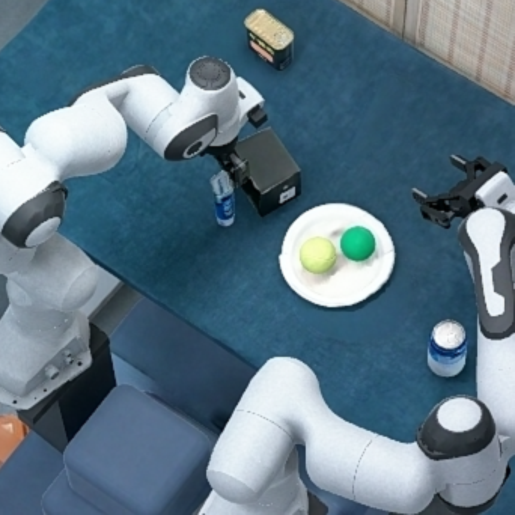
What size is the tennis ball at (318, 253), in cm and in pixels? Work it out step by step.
Actual span ≈ 6.6 cm
Edge pixels: (318, 236), (318, 273)
Span in pixels = 273 − 236 = 37 px
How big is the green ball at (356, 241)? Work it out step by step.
Actual span ≈ 6.4 cm
Edge pixels: (345, 230), (370, 255)
Span in pixels = √((370 − 345)² + (255 − 230)²) = 35 px
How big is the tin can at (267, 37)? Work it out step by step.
Actual span ≈ 11.7 cm
Edge pixels: (245, 20), (293, 58)
Span in pixels = √((293 − 245)² + (58 − 20)²) = 61 px
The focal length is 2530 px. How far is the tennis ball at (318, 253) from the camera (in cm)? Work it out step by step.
Distance = focal length × actual span / span in pixels = 2530 × 6.6 / 37 = 451.3 cm
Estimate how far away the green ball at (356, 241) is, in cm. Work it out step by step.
Distance = focal length × actual span / span in pixels = 2530 × 6.4 / 35 = 462.6 cm
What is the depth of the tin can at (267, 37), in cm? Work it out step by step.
Distance = focal length × actual span / span in pixels = 2530 × 11.7 / 61 = 485.3 cm
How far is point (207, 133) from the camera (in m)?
4.13
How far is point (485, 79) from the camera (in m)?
4.70
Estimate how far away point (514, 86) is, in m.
4.65
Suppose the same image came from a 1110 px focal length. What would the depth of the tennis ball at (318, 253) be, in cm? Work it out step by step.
Distance = focal length × actual span / span in pixels = 1110 × 6.6 / 37 = 198.0 cm
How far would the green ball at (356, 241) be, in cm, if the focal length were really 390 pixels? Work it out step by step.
Distance = focal length × actual span / span in pixels = 390 × 6.4 / 35 = 71.3 cm
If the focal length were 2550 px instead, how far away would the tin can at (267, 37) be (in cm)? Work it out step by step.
Distance = focal length × actual span / span in pixels = 2550 × 11.7 / 61 = 489.1 cm
